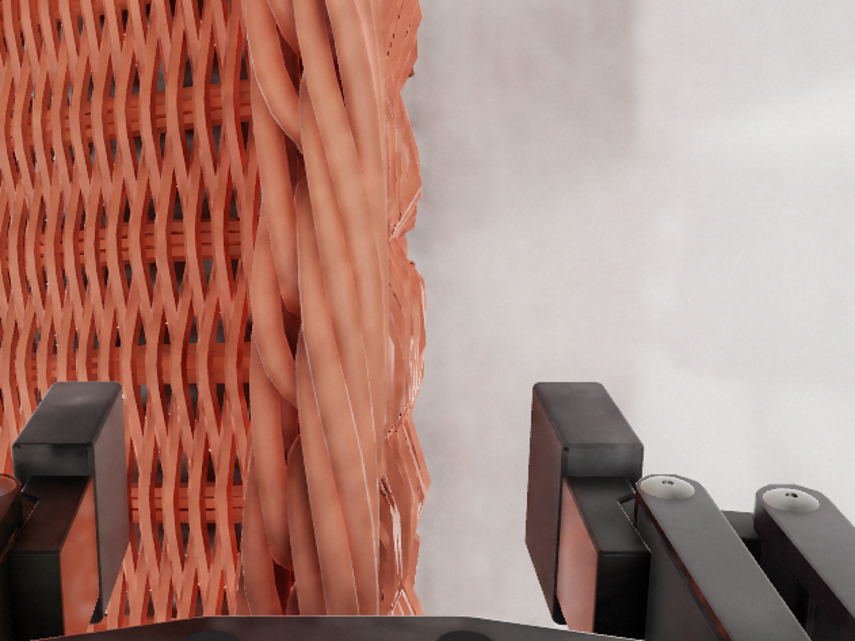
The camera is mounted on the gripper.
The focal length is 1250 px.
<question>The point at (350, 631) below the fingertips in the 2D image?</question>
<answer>Yes.</answer>
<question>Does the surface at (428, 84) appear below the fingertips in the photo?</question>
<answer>No.</answer>
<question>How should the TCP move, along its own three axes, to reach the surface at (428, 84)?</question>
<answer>1.7 centimetres right, 3.1 centimetres up and 8.5 centimetres forward in the gripper frame.</answer>
